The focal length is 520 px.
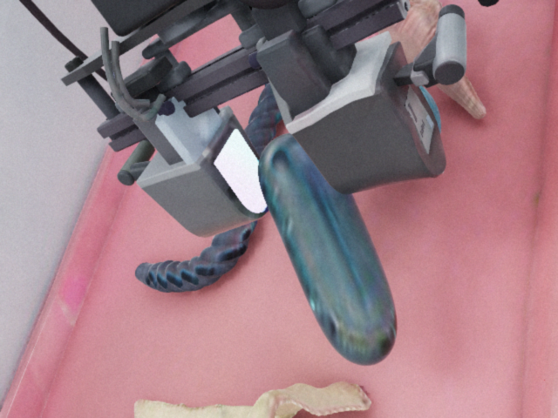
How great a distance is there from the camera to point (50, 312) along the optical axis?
32.0 cm

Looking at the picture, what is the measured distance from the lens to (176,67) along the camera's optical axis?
5.67 inches

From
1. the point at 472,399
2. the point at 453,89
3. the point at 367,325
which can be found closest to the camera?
the point at 367,325

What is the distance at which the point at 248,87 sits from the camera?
0.136 metres

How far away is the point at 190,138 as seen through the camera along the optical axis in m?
0.148

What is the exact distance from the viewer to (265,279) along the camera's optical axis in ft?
0.788

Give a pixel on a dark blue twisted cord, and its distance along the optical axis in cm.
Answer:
(173, 276), 25.9 cm

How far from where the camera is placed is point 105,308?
0.310 metres

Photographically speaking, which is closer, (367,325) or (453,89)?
(367,325)

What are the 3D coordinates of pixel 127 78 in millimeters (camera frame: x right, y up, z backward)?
(-42, 36, -144)

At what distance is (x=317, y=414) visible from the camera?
0.169 m

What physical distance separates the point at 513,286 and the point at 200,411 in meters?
0.139

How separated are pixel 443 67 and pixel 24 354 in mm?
301

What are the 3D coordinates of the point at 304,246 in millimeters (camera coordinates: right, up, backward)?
(7, -10, -148)

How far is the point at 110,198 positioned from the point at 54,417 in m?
0.137

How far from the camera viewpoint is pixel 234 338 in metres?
0.236

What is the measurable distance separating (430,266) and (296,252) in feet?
0.217

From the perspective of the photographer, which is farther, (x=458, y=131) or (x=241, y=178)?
(x=458, y=131)

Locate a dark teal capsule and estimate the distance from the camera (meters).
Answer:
[336,287], 0.144 meters
